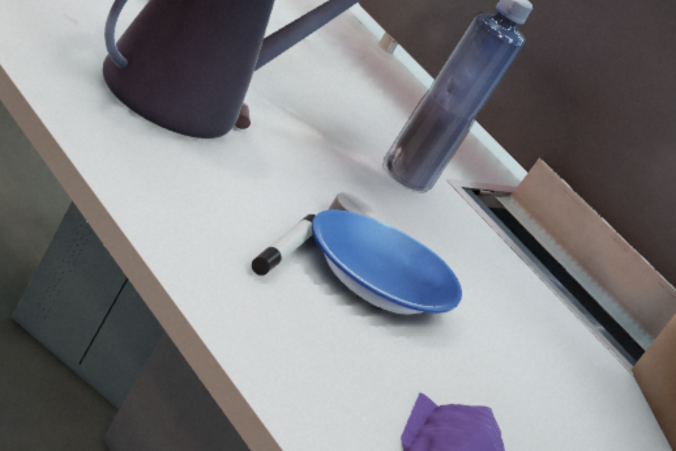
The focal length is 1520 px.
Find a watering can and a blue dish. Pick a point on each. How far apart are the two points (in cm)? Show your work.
Watering can: pixel (225, 25), depth: about 143.9 cm
Blue dish: pixel (410, 288), depth: about 144.3 cm
Offset in the image plane: about 30.5 cm
Depth offset = 144.3 - 143.9 = 0.4 cm
Straight-line distance = sqrt(offset in the image plane^2 + depth offset^2) = sqrt(30.5^2 + 0.4^2) = 30.5 cm
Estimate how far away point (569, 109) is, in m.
1.760
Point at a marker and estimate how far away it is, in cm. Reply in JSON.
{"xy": [287, 238], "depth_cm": 137.2}
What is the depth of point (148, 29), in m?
1.462
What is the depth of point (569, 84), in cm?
176.1
